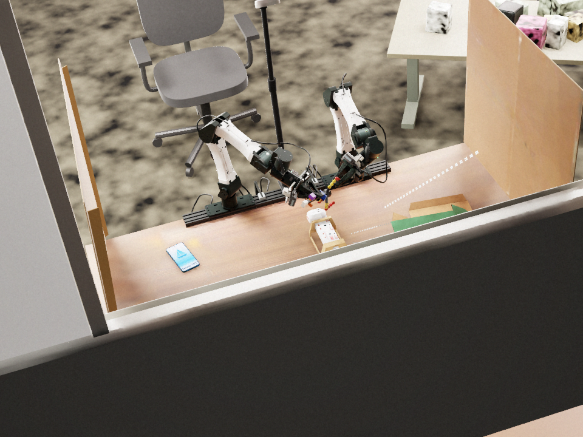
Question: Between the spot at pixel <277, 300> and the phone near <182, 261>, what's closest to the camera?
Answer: the spot at pixel <277, 300>

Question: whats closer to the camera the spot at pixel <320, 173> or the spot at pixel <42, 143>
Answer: the spot at pixel <42, 143>

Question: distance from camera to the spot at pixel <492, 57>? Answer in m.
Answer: 3.74 metres

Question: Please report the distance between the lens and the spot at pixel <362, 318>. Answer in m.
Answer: 3.33 metres

